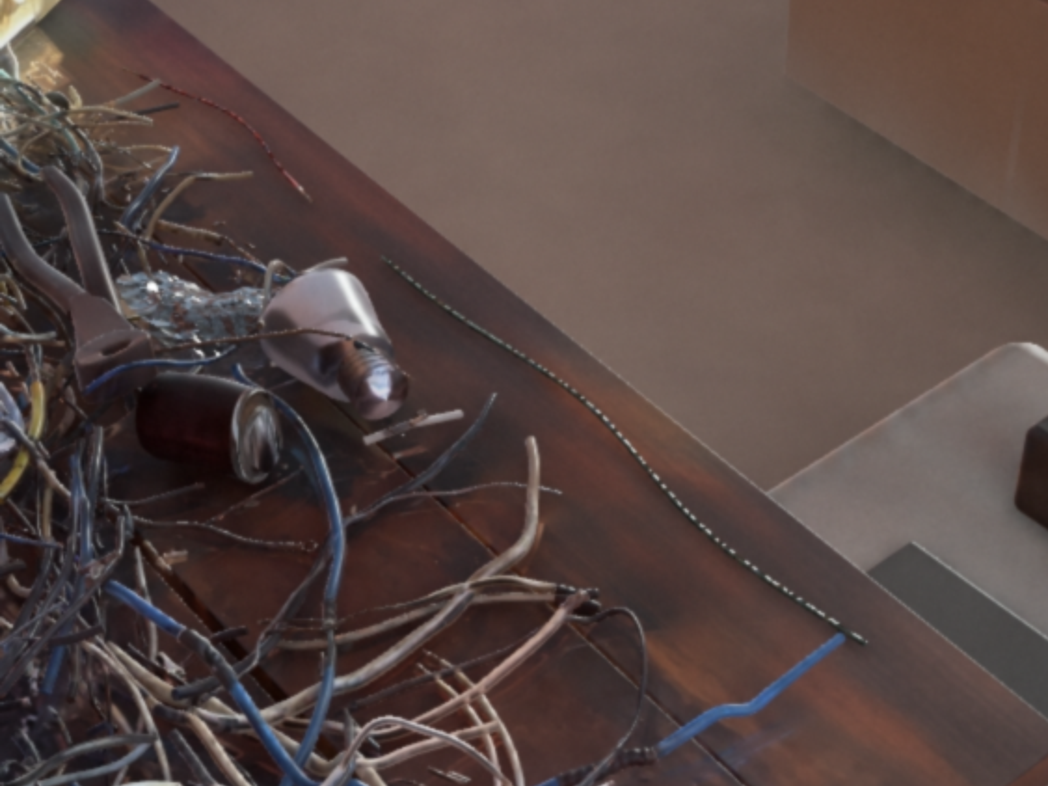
- Along whichever side is longest, how long is the dark cylinder?
- That's around 6.3 centimeters.
- For my lab report, what is the width of the dark cylinder?
- About 3.9 centimeters.
- Report the depth value at the light bulb.
- I'd estimate 90.3 centimeters.
